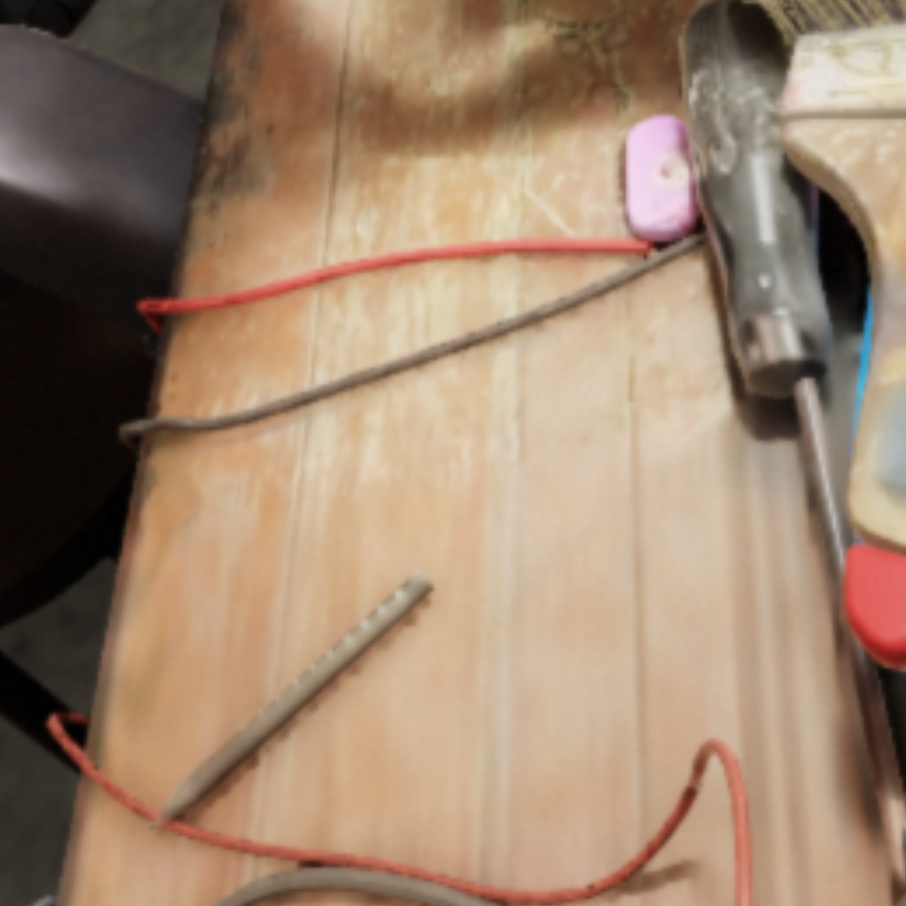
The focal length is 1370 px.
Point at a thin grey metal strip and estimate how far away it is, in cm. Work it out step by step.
Position in the image: (404, 596)
Opposite edges: (147, 831), (429, 577)
Span in the image = √((429 - 147)² + (831 - 577)²) = 380 px
True span ≈ 8.6 cm
Depth = focal length · true span / span in the image = 1370 · 8.6 / 380 = 31.0 cm
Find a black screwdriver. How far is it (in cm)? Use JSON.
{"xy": [771, 292], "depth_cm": 30.3}
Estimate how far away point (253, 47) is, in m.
0.448
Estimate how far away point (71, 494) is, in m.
0.745
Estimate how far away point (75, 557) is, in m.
0.740
